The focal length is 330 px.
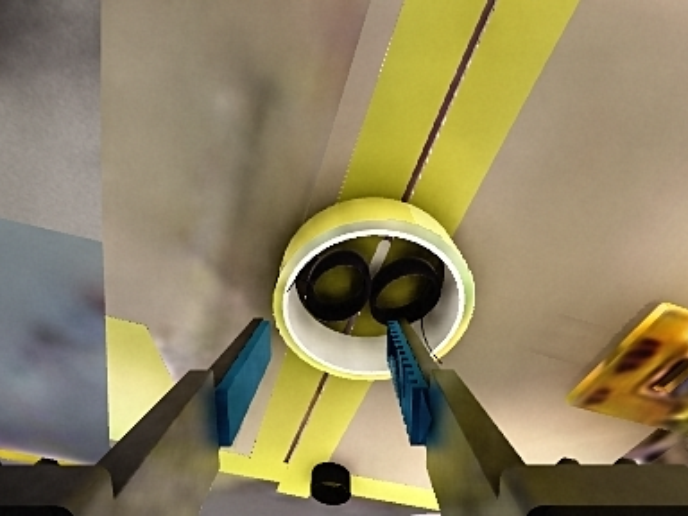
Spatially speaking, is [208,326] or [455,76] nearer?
[455,76]

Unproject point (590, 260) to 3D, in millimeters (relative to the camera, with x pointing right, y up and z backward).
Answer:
(118, -1, -159)

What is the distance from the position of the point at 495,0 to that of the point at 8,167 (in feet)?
2.220

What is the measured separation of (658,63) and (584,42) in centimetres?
2.9

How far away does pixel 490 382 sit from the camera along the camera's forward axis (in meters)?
0.200

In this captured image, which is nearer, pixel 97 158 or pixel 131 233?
pixel 131 233

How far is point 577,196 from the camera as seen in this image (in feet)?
0.469

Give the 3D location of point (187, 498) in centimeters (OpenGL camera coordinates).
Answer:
(-3.1, -4.8, -6.5)

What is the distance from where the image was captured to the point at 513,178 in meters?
0.139

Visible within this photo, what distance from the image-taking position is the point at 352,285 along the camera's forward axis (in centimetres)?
16.5

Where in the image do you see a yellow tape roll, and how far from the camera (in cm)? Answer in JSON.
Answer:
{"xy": [292, 325], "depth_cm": 14.9}

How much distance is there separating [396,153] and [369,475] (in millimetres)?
239

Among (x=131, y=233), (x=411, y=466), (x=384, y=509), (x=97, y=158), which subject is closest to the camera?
(x=131, y=233)

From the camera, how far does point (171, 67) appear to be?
0.118 m

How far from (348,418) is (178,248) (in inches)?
5.92

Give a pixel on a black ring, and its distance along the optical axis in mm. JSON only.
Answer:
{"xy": [395, 273], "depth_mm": 149}

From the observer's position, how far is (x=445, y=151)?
5.24 inches

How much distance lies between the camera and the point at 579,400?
197mm

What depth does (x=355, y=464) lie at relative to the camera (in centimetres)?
24.4
